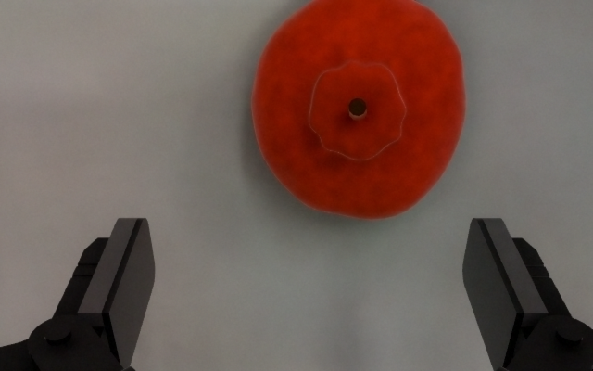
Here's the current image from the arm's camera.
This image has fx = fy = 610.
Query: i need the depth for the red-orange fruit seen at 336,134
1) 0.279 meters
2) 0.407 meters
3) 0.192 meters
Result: 3
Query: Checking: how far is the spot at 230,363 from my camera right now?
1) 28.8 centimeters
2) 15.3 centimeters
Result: 1
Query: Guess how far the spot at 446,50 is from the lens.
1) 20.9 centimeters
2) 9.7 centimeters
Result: 1
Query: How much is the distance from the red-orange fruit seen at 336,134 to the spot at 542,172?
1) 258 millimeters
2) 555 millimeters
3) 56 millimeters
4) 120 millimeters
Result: 4
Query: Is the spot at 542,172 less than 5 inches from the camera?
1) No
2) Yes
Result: 1
